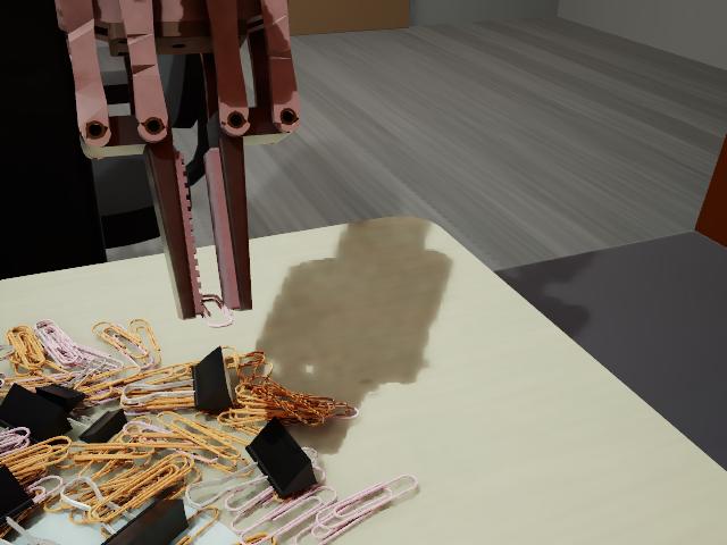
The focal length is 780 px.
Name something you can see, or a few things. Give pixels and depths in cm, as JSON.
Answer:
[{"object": "black binder clip", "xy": [268, 454], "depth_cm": 32.2}, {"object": "pink paper clip", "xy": [277, 509], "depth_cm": 30.9}]

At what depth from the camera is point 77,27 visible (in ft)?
0.83

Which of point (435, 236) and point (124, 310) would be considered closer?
point (124, 310)

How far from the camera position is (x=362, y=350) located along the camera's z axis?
1.347 ft

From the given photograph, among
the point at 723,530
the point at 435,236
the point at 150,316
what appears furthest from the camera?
the point at 435,236

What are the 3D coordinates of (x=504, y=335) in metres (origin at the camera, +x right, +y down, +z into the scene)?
(0.077, 0.034, 0.426)

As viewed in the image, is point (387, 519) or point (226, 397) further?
point (226, 397)

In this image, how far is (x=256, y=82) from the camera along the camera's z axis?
29.6 centimetres

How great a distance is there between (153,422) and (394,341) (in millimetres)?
133

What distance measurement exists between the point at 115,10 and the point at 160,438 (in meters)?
0.18

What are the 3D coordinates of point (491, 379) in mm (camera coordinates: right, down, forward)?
(64, 54, 390)

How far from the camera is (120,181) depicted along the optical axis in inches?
49.99

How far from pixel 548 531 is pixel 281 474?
107 mm

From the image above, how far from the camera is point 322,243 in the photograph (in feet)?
1.70

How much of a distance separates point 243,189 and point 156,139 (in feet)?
0.11

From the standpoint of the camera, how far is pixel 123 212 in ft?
3.82

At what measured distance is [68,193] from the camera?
2.296 ft

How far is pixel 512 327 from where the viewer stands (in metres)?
0.43
